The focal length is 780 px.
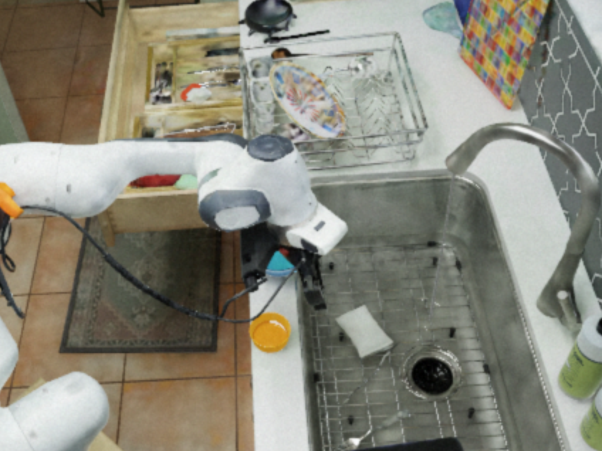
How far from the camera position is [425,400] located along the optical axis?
5.270 feet

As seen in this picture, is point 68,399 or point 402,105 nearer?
point 68,399

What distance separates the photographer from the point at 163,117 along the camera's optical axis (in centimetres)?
205.9

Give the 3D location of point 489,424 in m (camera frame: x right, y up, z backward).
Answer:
(0.370, -0.394, -1.603)

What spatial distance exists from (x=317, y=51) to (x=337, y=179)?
0.43m

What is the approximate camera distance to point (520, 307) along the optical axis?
1.51 meters

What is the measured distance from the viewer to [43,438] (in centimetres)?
110.5

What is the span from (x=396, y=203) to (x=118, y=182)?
0.78 metres

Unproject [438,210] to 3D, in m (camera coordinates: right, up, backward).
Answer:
(0.310, 0.035, -1.811)

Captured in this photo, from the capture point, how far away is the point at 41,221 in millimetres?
2846

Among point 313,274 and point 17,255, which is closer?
point 313,274

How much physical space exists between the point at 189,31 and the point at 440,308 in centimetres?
111.8

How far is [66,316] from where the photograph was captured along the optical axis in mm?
2574

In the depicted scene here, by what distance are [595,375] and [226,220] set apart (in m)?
0.64

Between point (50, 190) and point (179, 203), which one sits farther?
point (179, 203)

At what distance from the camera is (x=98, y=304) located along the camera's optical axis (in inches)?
102.53

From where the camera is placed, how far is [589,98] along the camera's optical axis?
1.46m
